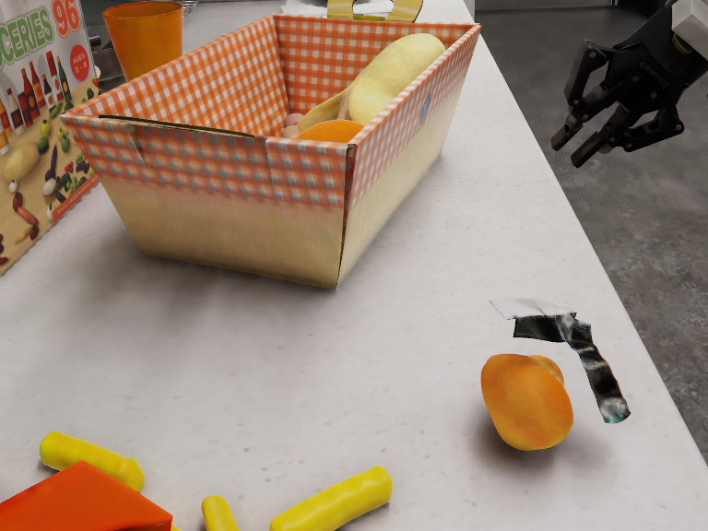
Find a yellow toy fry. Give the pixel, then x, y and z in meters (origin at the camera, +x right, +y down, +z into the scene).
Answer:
[219, 514], at (-0.051, 0.095, 0.292)

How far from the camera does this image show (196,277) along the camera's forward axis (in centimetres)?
46.4

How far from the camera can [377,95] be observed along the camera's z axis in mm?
541

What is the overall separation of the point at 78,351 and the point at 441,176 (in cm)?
29.9

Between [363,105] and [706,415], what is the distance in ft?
4.496

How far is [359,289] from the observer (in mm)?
445

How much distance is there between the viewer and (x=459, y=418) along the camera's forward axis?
13.66 inches

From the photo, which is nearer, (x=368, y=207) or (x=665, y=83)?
(x=368, y=207)

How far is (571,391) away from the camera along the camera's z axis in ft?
1.181

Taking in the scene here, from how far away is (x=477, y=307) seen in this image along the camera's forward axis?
42.4 cm

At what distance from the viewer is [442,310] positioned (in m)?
0.423

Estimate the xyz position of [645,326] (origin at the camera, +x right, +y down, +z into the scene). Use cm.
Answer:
(72.3, 15.2, 189.0)

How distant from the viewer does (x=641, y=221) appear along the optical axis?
2.371 m

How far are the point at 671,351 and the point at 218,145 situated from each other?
1642mm

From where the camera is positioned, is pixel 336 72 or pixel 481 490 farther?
pixel 336 72

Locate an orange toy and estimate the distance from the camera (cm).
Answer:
(533, 405), 30.0 cm

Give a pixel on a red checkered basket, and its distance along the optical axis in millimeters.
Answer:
(297, 216), 415 millimeters

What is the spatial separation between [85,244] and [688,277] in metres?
1.914

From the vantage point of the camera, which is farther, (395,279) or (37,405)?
(395,279)

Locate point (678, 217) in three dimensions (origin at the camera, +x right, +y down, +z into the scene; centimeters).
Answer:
(101.8, -15.2, 238.8)
